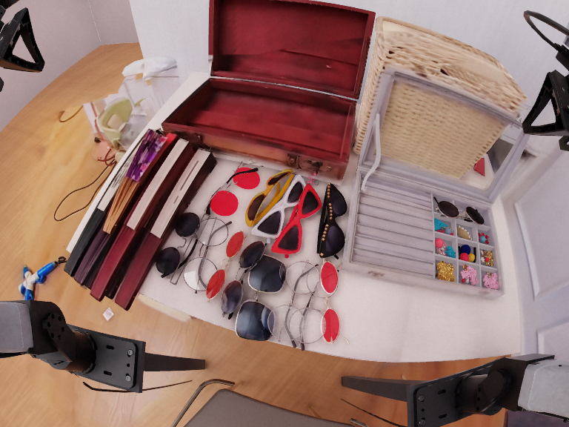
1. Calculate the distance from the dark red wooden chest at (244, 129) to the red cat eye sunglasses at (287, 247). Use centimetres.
Between the dark red wooden chest at (244, 129) and the red cat eye sunglasses at (287, 247), the distance is 29 centimetres.
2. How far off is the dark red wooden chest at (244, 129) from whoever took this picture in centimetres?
The dark red wooden chest at (244, 129) sits 55 centimetres from the camera.
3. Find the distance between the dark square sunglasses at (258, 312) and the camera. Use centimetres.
Looking through the camera, the dark square sunglasses at (258, 312) are about 36 centimetres away.
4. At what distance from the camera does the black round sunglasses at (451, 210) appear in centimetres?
The distance between the lens and the black round sunglasses at (451, 210) is 44 centimetres.
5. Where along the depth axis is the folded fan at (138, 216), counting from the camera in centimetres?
The camera's distance to the folded fan at (138, 216) comes out to 40 centimetres.
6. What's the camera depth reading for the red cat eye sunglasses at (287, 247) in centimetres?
From where the picture was taken, the red cat eye sunglasses at (287, 247) are about 42 centimetres away.
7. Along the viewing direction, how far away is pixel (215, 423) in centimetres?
Pixel (215, 423) is at a depth of 52 centimetres.
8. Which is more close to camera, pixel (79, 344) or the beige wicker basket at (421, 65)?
Of pixel (79, 344) and the beige wicker basket at (421, 65), nearest the camera position is pixel (79, 344).
